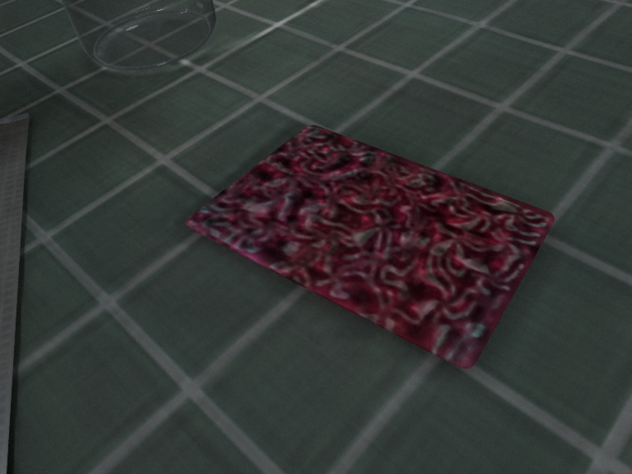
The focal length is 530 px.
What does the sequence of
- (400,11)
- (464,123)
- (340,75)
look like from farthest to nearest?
(400,11) → (340,75) → (464,123)

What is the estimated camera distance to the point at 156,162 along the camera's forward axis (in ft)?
0.610

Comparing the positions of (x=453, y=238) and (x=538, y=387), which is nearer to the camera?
(x=538, y=387)

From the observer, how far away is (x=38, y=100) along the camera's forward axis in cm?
22.3

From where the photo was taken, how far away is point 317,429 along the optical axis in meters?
0.116

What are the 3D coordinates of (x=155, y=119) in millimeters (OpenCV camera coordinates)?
(-62, -45, 204)

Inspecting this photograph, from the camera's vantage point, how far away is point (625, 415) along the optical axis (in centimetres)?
11.2

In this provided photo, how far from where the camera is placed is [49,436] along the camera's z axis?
12.1 cm

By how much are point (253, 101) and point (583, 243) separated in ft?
0.420

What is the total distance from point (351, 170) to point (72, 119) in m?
0.118

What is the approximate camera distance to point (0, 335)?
14.0 centimetres

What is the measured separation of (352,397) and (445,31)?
17.1 centimetres

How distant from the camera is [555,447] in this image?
109mm

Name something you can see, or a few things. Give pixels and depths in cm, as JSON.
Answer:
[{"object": "pink patterned rectangle", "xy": [462, 252], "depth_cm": 14.3}]

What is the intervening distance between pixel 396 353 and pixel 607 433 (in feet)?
0.153

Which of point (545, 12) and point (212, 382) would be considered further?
point (545, 12)

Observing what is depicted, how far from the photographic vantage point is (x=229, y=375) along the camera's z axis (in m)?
0.127

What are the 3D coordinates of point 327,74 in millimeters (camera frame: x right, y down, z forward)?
(5, -66, 214)
